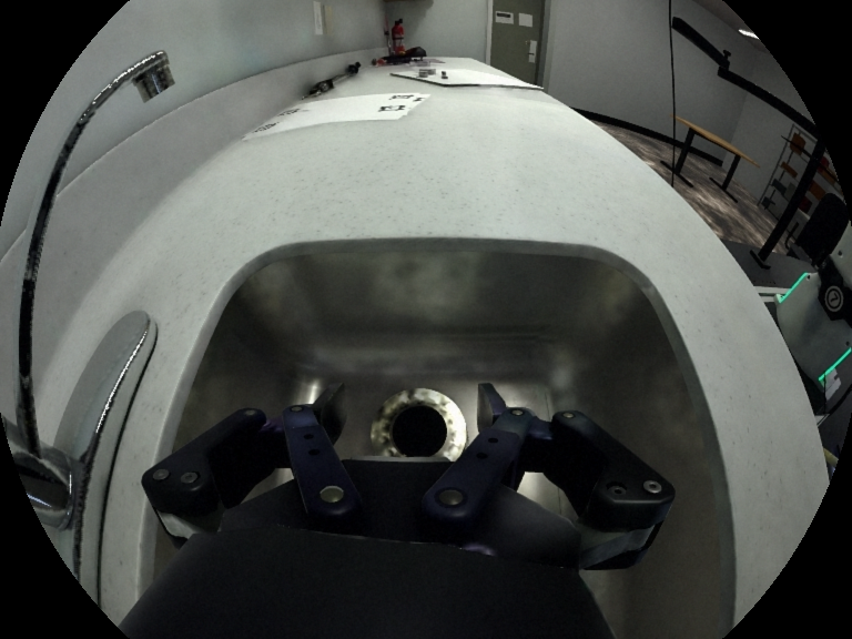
Input: Give the horizontal offset in the image from the fingertips to the point at x=367, y=307. Answer in millimetres. Answer in JSON. Positive means left.
Output: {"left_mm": 39}
Input: how much to move the arm left or right and up or down so it lines up with the point at x=310, y=189
Answer in millimetres. Answer in JSON. Positive means left and up.
Output: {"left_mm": 87, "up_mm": 140}
Input: Gripper-to-point at x=579, y=338 alignment offset, please. Answer in millimetres. Answer in JSON. Use signs: + is left and up.
Output: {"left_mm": -146, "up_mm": 13}
Input: Along the gripper's forward direction, how far do the fingertips have left to the point at x=367, y=307? Answer in millimetres. Answer in JSON.
Output: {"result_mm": 88}
Input: Would moving the gripper 70mm in its pointing direction leave it still before the point at x=579, y=338? Answer in JSON.
Output: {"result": true}
Input: Give the along-axis distance from the fingertip plane to the point at x=310, y=189. Answer in millimetres. Answer in JSON.
Output: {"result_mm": 80}
